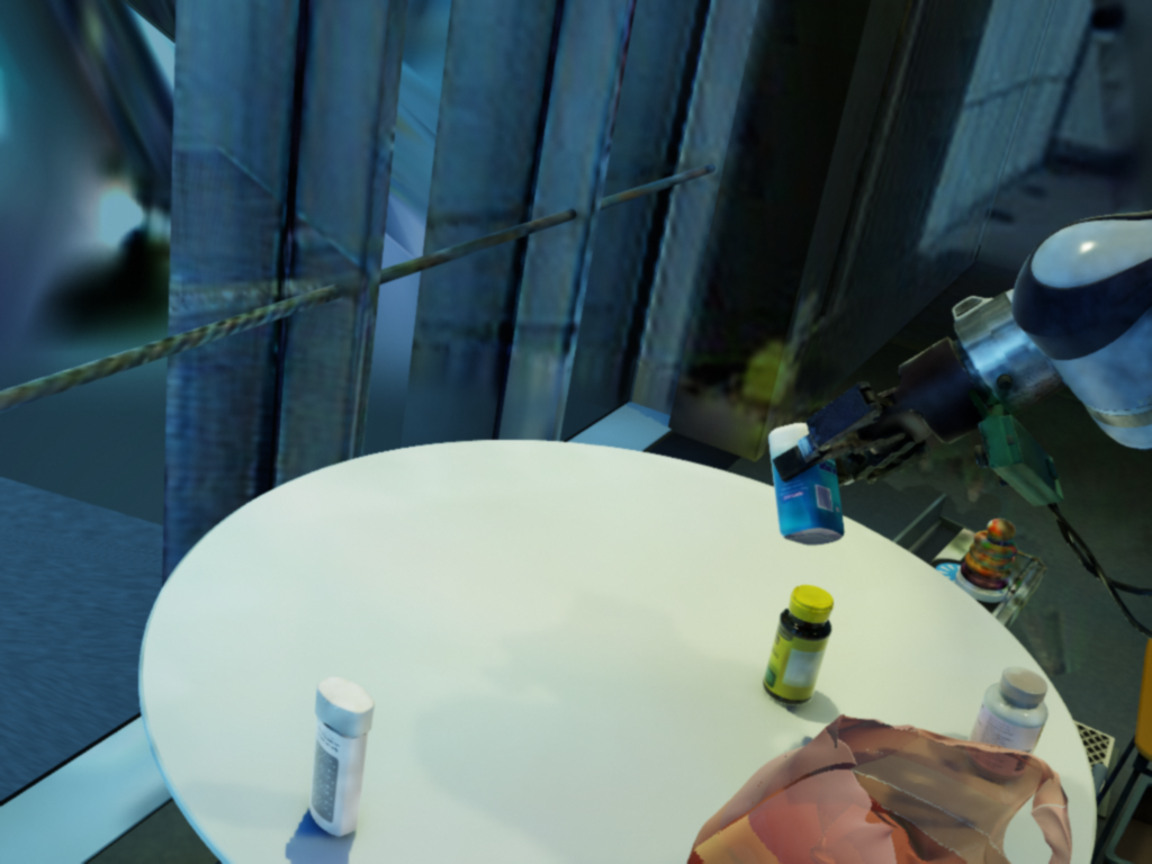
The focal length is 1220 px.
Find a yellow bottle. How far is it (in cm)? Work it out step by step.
Location: (785, 686)
Edges: (770, 651), (821, 666)
Span in the image = √((821 - 770)² + (666 - 651)²) = 53 px
Physical span ≈ 4.9 cm
Depth = focal length × physical span / span in the image = 1220 × 4.9 / 53 = 112.8 cm
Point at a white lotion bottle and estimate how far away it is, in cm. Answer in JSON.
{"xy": [332, 785], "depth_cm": 90.6}
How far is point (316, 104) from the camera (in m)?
2.32
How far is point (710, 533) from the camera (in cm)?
144.6
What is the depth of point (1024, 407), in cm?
94.5
